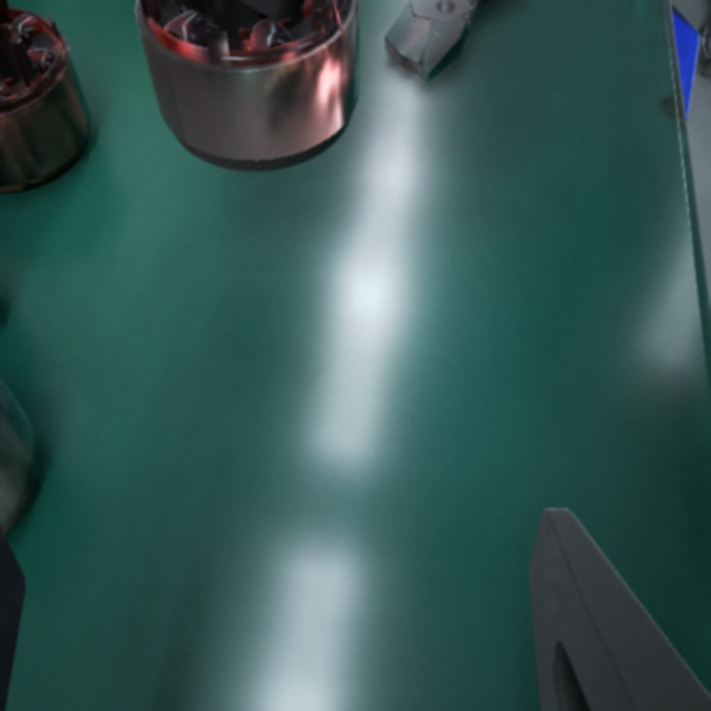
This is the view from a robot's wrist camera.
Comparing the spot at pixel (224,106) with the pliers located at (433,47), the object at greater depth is the pliers located at (433,47).
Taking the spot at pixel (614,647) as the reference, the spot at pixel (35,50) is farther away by 6.4 in.
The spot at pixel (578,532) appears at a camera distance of 3.8 in.
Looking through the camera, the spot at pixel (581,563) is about 3.6 in away.
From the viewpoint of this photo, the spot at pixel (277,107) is 7.2 in away.
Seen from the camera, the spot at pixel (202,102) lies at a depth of 7.2 in.
